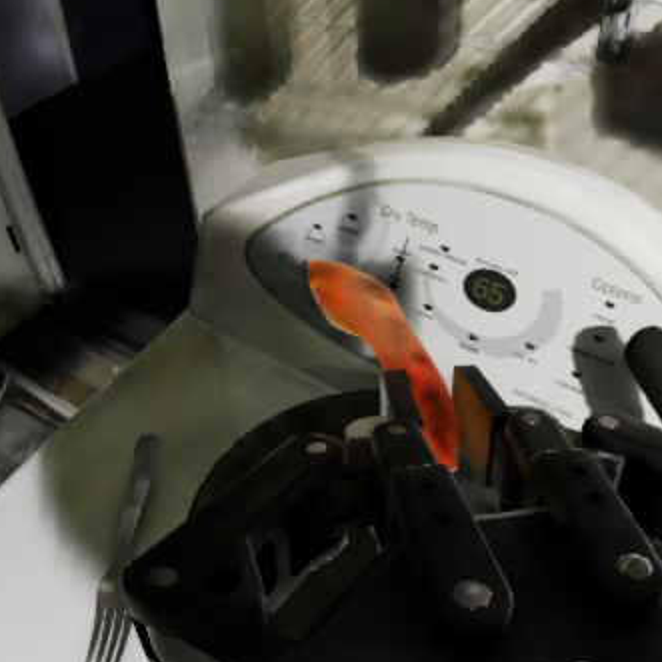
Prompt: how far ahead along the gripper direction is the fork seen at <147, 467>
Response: Estimated 15.1 cm.

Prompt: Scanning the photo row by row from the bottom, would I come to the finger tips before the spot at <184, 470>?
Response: No.

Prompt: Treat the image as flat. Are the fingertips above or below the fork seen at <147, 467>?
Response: The fingertips appear above the fork seen at <147, 467> in the image.

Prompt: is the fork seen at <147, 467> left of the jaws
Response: Yes.

